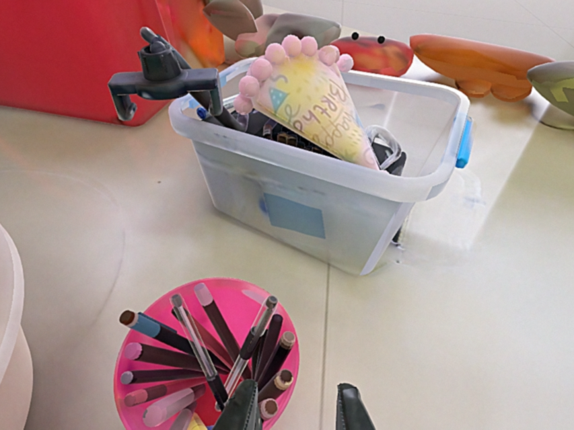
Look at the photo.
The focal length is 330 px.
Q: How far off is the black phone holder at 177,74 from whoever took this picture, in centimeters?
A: The camera is 24.5 cm from the black phone holder at 177,74.
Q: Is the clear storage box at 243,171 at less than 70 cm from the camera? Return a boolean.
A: true
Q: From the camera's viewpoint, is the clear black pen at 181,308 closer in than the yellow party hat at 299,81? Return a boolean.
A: true
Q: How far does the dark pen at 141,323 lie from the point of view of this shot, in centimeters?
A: The depth is 21.9 cm.
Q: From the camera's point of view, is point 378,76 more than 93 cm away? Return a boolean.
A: false
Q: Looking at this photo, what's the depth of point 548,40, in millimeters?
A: Roughly 1138 mm.
